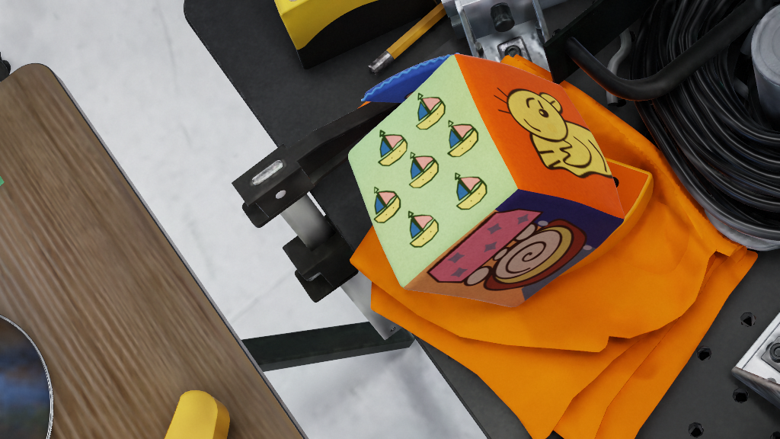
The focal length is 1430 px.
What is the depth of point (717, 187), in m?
0.66
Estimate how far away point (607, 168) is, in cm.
65.0
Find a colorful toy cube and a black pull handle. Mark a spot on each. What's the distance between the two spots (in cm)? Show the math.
Colorful toy cube: pixel (497, 221), depth ≈ 60.1 cm
Black pull handle: pixel (583, 31), depth ≈ 68.5 cm
Gap in the image plane ≈ 10.2 cm
Depth gap = 68.5 - 60.1 = 8.4 cm
Straight-line distance = √(gap in the image plane² + depth gap²) = √(10.2² + 8.4²) = 13.2 cm
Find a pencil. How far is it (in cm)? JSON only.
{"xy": [394, 50], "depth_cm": 76.7}
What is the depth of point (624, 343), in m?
0.66
